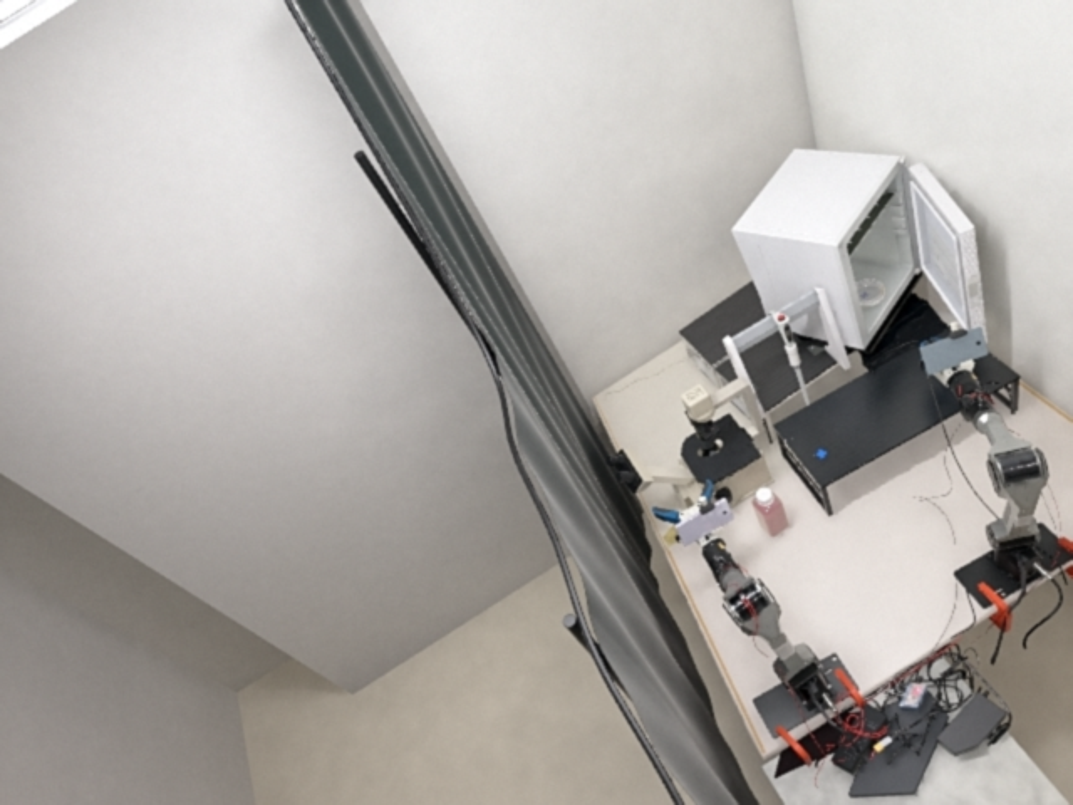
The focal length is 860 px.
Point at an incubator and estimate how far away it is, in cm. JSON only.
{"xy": [829, 208], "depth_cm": 215.4}
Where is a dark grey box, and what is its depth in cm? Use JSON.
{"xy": [959, 733], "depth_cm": 188.4}
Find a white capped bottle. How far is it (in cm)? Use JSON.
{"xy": [770, 508], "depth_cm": 220.6}
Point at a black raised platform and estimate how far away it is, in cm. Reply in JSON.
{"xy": [870, 406], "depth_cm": 225.3}
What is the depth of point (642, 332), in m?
2.752
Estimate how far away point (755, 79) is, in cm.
231.6
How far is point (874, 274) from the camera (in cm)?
242.3
